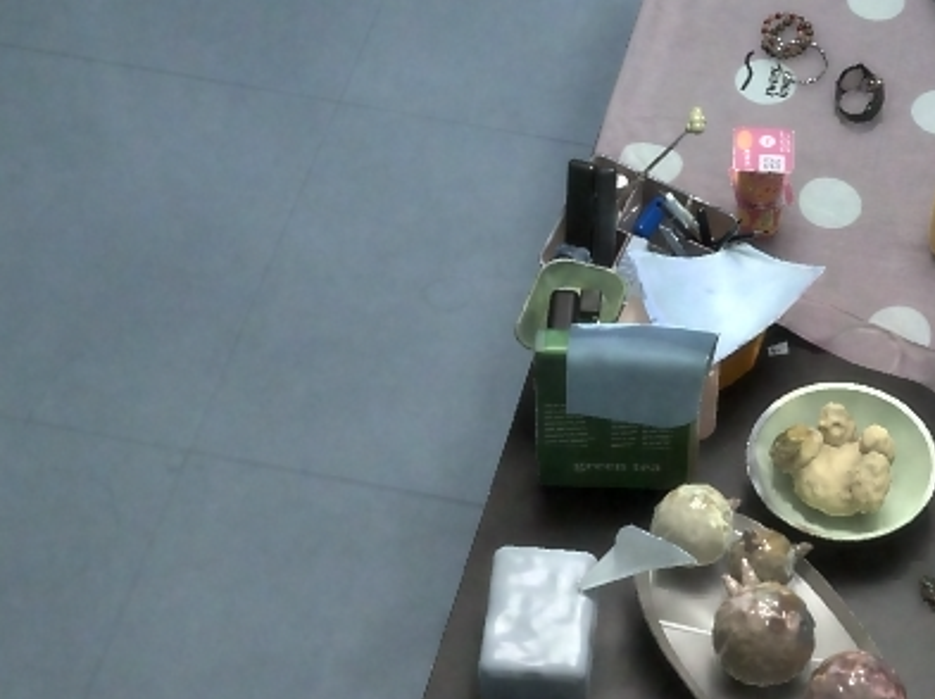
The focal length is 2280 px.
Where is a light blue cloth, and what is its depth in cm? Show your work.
Location: (664, 386)
Edges: (566, 371), (704, 378)
Size in pixels = sqrt((704 - 566)^2 + (378 - 371)^2) = 138 px
True size ≈ 12.8 cm
Distance from the camera = focal length * true size / size in pixels = 2280 * 12.8 / 138 = 211.5 cm
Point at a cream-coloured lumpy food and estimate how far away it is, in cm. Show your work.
Location: (850, 469)
Edges: (782, 431), (889, 490)
Size in pixels = sqrt((889 - 782)^2 + (490 - 431)^2) = 122 px
True size ≈ 12.2 cm
Distance from the camera = focal length * true size / size in pixels = 2280 * 12.2 / 122 = 228.0 cm
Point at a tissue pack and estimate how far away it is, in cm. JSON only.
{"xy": [546, 635], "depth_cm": 207.0}
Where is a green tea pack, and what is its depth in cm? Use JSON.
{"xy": [641, 445], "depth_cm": 221.4}
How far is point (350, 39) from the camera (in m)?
3.267
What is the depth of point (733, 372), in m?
2.303
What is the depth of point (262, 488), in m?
2.779
